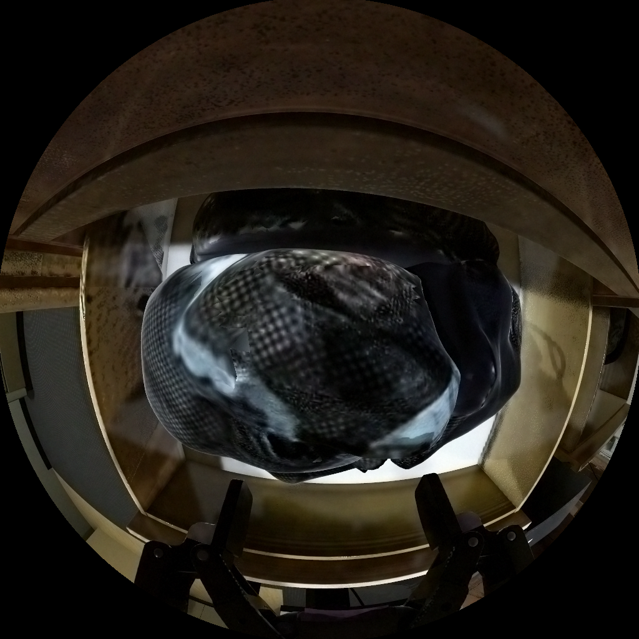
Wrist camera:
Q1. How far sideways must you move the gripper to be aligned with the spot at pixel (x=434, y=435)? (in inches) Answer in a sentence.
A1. Measured left/right from the fingertips, the spot at pixel (x=434, y=435) sits 2.5 inches right.

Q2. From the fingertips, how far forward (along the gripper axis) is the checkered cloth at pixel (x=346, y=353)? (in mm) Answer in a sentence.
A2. To be level with the checkered cloth at pixel (x=346, y=353), the gripper must still advance 32 millimeters.

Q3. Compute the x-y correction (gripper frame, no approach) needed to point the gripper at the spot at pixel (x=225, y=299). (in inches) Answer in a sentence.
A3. The in-plane displacement from the gripper axis to the spot at pixel (x=225, y=299) amounts to 2.5 inches left and 3.3 inches up.

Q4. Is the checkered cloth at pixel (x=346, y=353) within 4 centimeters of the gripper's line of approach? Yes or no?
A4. no

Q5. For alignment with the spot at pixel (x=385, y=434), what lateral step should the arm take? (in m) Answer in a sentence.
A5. In the left-right direction, the spot at pixel (x=385, y=434) is displaced from the claw by 0.029 meters right.

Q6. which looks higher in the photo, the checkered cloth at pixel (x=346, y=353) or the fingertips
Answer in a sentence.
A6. The checkered cloth at pixel (x=346, y=353) is higher in the photo.

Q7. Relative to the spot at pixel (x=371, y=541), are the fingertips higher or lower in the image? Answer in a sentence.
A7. The fingertips are higher in the image.

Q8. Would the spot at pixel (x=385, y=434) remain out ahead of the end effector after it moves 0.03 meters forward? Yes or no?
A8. no

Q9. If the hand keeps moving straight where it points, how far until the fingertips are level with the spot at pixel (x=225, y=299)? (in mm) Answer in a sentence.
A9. In the pointing direction, the distance still to close between the jaws and the spot at pixel (x=225, y=299) is 51 millimeters.

